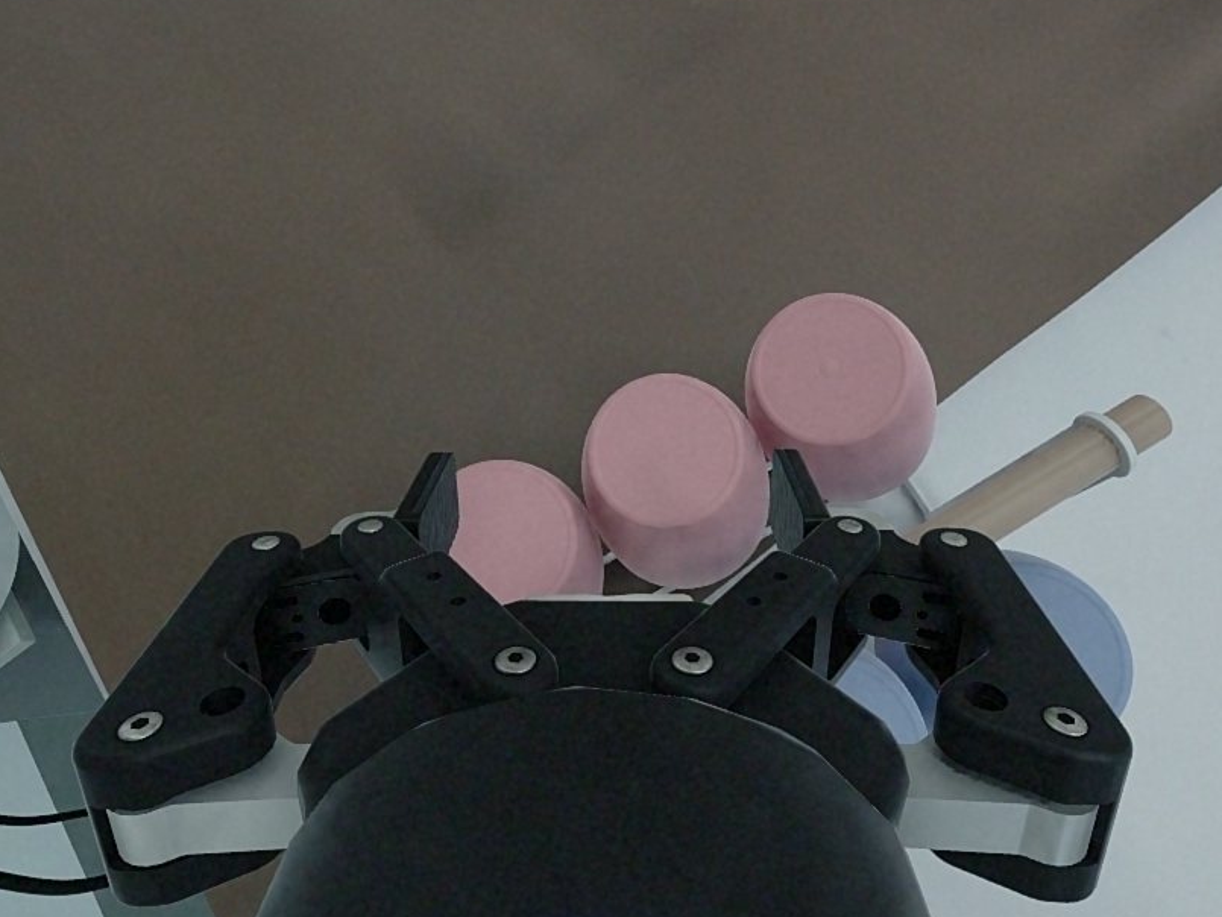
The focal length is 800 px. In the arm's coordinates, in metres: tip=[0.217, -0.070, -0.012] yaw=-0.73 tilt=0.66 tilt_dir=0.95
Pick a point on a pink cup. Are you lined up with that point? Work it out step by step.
Pink cup: at (712, 491)
Going straight down, the gripper lands at: (628, 497)
Error right in the picture ≈ 0.027 m
Error up in the picture ≈ 0.001 m
Picture right, in the arm's axes = (cos(yaw), sin(yaw)) = (cos(-0.73), sin(-0.73)) = (0.745, -0.667)
Picture up, in the arm's axes = (-sin(yaw), cos(yaw)) = (0.667, 0.745)
Move = error right · picture right + error up · picture up = 0.027 · (0.745, -0.667) + 0.001 · (0.667, 0.745) = (0.021, -0.017) m
New position = tip + move = (0.217, -0.070) + (0.021, -0.017) = (0.238, -0.087) m
Length of the move = √(0.021² + (-0.017)²) = 0.027 m
Lined up (within 0.02 m)? 0.027 ≥ 0.02, so no
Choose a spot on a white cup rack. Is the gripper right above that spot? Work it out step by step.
White cup rack: at (996, 506)
Going straight down, the gripper lands at: (628, 497)
Error right in the picture ≈ 0.105 m
Error up in the picture ≈ -0.008 m
Picture right, in the arm's axes = (cos(yaw), sin(yaw)) = (cos(-0.73), sin(-0.73)) = (0.745, -0.667)
Picture up, in the arm's axes = (-sin(yaw), cos(yaw)) = (0.667, 0.745)
Move = error right · picture right + error up · picture up = 0.105 · (0.745, -0.667) + (-0.008) · (0.667, 0.745) = (0.073, -0.076) m
New position = tip + move = (0.217, -0.070) + (0.073, -0.076) = (0.290, -0.146) m
Length of the move = √(0.073² + (-0.076)²) = 0.105 m
Lined up (within 0.02 m)? 0.105 ≥ 0.02, so no
